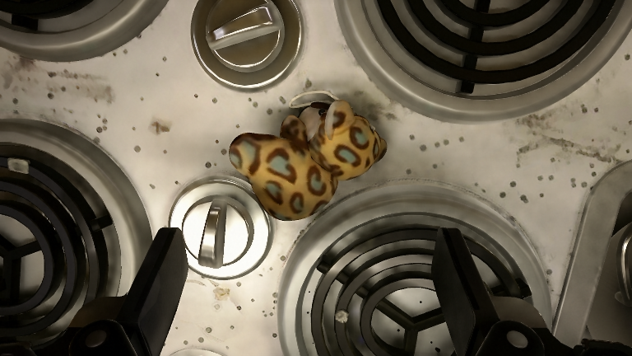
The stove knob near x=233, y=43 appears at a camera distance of 181 millimeters.
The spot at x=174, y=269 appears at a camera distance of 128 millimeters.
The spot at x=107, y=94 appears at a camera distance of 200 millimeters.
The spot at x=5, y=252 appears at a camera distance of 201 millimeters.
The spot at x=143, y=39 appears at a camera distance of 195 millimeters.
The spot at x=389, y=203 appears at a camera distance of 188 millimeters.
